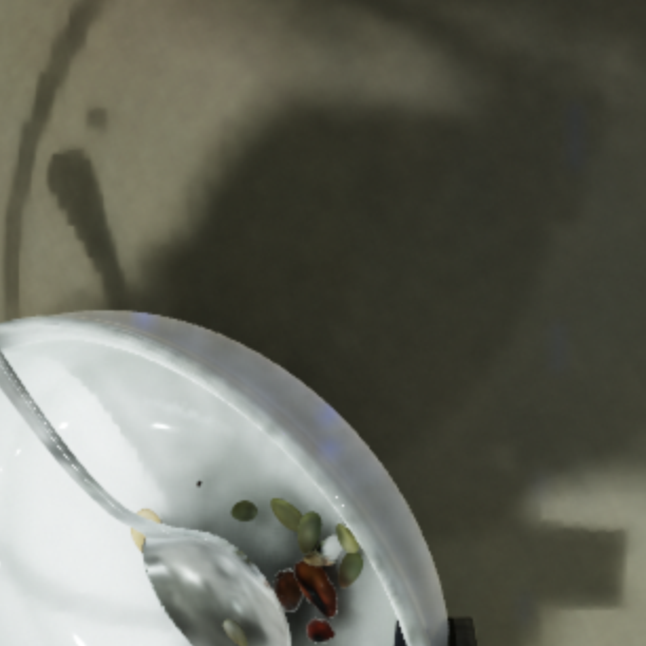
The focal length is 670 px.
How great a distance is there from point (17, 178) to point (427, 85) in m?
0.159

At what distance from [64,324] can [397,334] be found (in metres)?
0.110

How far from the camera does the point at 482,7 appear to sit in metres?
0.188

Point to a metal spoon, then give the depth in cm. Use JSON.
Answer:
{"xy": [184, 585], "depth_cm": 18.7}

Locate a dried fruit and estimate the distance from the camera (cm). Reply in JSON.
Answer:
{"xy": [319, 587], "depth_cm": 16.9}

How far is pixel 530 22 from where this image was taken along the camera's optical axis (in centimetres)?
18.4

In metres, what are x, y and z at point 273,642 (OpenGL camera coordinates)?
(-0.017, -0.094, -0.182)

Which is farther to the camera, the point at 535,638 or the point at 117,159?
the point at 117,159

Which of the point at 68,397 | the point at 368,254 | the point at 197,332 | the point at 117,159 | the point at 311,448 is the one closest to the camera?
the point at 311,448

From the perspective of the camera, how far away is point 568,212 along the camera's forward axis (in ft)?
0.615

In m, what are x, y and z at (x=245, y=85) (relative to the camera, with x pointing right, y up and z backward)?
(-0.027, 0.079, -0.212)

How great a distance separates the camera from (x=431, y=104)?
196mm

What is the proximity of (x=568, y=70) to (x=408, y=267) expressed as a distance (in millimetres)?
79

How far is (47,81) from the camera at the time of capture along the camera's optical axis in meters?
0.235

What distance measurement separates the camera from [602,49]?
0.179 meters

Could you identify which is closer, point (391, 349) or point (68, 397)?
point (68, 397)

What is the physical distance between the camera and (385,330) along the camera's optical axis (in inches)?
8.17

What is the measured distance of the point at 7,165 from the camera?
244mm
